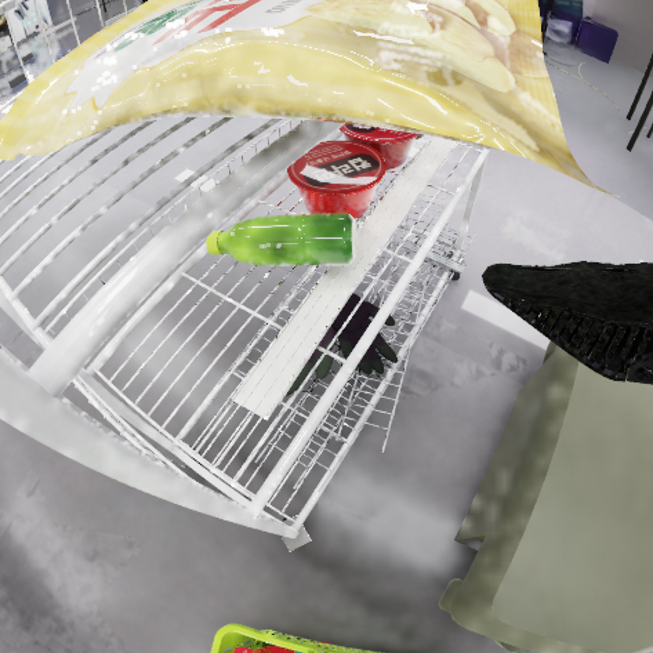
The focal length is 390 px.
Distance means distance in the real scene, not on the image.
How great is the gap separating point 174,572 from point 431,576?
17.97 inches

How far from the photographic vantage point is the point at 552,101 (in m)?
0.082

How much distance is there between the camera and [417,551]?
58.8 cm

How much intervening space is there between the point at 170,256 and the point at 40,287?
46.01 inches

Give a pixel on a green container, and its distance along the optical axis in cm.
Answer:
(332,231), 40.5 cm

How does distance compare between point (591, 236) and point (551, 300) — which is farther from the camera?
point (591, 236)

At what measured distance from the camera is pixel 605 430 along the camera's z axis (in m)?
0.410

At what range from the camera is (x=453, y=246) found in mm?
832

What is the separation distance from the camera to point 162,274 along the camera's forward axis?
11.5cm

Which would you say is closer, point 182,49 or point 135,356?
point 182,49

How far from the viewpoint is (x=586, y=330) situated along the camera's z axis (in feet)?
0.285

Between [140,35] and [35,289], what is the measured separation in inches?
45.96

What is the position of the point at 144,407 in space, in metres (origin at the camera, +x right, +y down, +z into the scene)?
(-0.389, 0.175, 0.752)

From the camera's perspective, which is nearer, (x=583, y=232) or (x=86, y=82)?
(x=86, y=82)

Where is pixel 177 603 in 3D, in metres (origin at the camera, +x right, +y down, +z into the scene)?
(-0.279, 0.498, 0.540)

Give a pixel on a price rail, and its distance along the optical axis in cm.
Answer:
(276, 373), 37.9 cm

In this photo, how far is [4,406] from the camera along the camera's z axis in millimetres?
76

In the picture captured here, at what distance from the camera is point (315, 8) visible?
0.277ft

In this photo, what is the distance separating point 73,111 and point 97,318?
73mm
